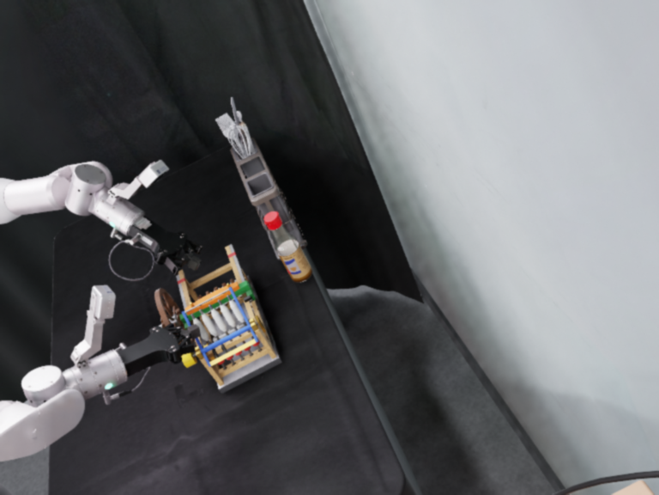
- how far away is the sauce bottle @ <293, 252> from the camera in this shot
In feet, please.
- roughly 4.5 ft
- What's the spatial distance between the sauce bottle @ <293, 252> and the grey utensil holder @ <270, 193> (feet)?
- roughly 0.4 ft
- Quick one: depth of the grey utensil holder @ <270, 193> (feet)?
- roughly 4.6 ft
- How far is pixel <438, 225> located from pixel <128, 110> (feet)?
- roughly 3.2 ft
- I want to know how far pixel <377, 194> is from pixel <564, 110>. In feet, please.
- roughly 4.2 ft
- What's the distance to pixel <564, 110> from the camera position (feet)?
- roughly 2.2 ft
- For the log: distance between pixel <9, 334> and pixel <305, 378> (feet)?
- roughly 5.0 ft
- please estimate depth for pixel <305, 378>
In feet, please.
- roughly 4.1 ft
